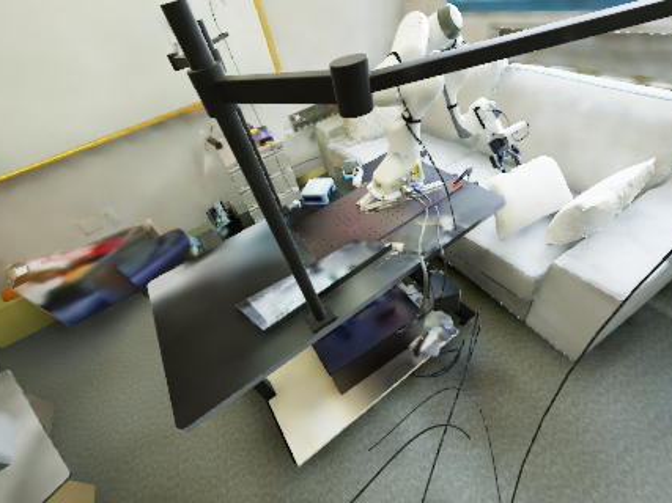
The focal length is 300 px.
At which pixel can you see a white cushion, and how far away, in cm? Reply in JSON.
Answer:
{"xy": [535, 200], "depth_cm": 127.5}

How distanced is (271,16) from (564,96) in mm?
1862

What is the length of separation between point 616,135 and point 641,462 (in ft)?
4.199

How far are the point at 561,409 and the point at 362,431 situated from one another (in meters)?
0.809

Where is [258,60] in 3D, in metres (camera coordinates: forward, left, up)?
(2.140, 0.545, 1.351)

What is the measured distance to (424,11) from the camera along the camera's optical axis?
230.5 centimetres

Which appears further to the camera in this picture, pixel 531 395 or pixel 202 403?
pixel 531 395

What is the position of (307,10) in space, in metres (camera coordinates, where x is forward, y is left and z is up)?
(2.128, 0.200, 1.704)

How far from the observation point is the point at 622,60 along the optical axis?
153.6cm

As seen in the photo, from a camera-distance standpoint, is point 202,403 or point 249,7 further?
point 249,7

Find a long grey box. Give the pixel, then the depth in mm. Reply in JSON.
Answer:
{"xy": [356, 250], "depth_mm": 972}

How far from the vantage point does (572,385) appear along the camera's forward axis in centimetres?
123.5

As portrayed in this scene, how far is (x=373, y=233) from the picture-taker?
40.86 inches

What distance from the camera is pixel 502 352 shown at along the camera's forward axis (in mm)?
1389

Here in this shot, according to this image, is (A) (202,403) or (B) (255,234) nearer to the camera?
(A) (202,403)

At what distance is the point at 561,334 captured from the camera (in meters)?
1.241

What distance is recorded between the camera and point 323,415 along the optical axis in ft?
4.157

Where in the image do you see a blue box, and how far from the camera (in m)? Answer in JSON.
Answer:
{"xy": [323, 192], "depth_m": 1.220}

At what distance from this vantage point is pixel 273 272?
1.029 meters

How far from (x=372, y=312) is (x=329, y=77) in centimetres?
110.5
